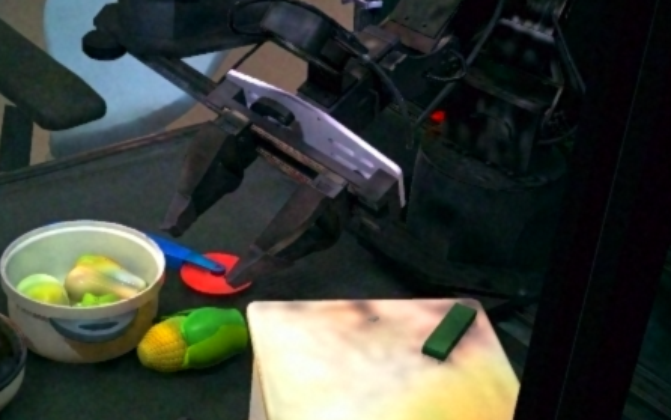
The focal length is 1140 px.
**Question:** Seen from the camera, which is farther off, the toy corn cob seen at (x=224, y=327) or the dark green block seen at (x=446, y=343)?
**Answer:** The toy corn cob, it's more distant.

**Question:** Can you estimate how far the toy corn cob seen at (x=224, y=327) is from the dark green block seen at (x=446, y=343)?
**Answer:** Looks like 19.9 cm.

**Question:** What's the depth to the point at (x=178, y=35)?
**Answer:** Maybe 129.6 cm.

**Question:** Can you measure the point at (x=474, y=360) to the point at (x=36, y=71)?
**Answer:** Somewhere around 91.6 cm.

